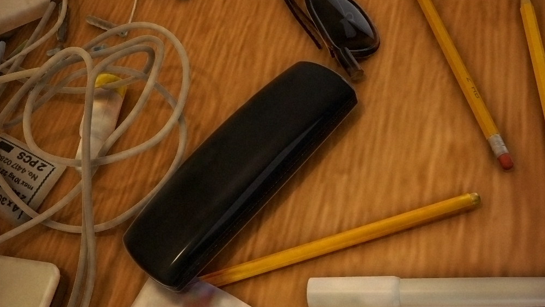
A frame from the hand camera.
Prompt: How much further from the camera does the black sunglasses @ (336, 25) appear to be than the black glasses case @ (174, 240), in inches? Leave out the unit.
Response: 2.5

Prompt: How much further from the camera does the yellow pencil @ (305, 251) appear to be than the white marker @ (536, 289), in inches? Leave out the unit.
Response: 1.9

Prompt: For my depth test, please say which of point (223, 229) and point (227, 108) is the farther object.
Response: point (227, 108)

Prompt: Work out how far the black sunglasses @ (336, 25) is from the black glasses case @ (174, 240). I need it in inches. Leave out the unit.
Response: 6.7

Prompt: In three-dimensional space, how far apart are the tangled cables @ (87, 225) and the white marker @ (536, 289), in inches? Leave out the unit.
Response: 9.1

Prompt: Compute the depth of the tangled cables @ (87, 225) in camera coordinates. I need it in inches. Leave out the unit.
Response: 13.5

